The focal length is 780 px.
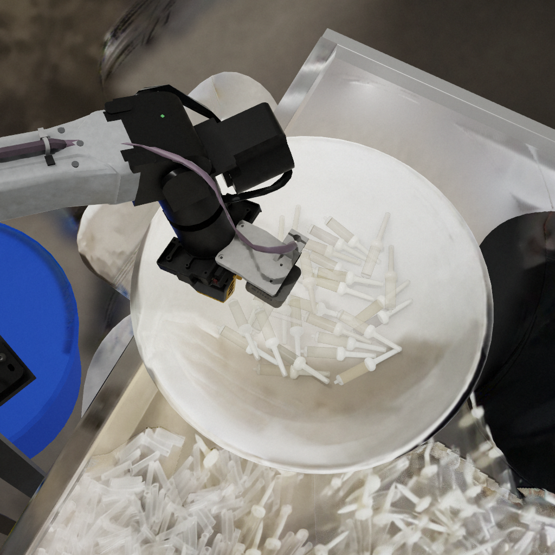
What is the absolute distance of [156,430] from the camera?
93.4 cm

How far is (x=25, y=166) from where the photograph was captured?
1.853 ft

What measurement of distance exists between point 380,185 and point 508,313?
0.234m

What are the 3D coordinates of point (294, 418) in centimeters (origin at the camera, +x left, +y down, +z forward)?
(-2.0, 16.8, 93.1)

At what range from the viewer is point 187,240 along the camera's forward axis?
2.433 feet

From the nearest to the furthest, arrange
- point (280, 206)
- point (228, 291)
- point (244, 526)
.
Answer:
1. point (228, 291)
2. point (244, 526)
3. point (280, 206)

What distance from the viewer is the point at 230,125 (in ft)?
2.217

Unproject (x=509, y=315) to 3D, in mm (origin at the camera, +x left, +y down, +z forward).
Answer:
(-302, 49, 1012)

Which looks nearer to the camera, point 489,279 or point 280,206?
point 489,279

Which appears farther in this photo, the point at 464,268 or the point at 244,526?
the point at 464,268

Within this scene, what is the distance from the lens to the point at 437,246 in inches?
39.05

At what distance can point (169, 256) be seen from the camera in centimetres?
77.2

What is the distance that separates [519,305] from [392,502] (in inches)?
12.21

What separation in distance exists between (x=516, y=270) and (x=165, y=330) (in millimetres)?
471

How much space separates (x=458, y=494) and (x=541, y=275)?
12.47 inches

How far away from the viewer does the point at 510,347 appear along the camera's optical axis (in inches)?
39.14

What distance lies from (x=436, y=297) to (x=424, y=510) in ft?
0.854

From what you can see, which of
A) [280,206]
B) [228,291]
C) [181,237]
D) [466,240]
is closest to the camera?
[181,237]

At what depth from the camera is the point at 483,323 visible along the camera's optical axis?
923mm

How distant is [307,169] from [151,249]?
0.233m

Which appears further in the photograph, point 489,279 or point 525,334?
point 525,334

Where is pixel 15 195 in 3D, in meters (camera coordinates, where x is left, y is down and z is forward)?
(0.191, -0.060, 0.567)

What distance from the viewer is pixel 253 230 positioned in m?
0.763
